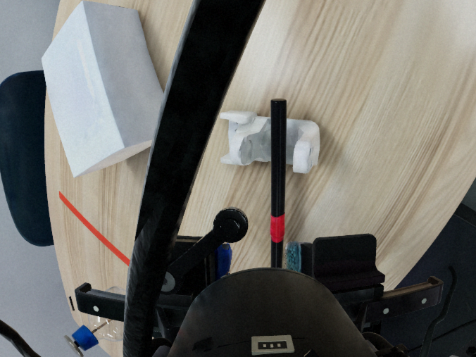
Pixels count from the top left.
* **offset from gripper axis to the stopper:** left by 28.1 centimeters, down by 21.9 centimeters
* **offset from gripper axis to the black rod at pixel (277, 169):** right by 1.5 centimeters, up by 6.3 centimeters
* **offset from gripper axis to the surface at (108, 78):** left by 13.2 centimeters, up by 14.1 centimeters
* **offset from gripper axis to the surface at (265, 23):** right by 0.8 centimeters, up by 18.7 centimeters
* **offset from gripper axis to the surface at (392, 246):** right by 12.6 centimeters, down by 1.1 centimeters
* **camera depth of the black rod at pixel (277, 169):** 20.4 centimeters
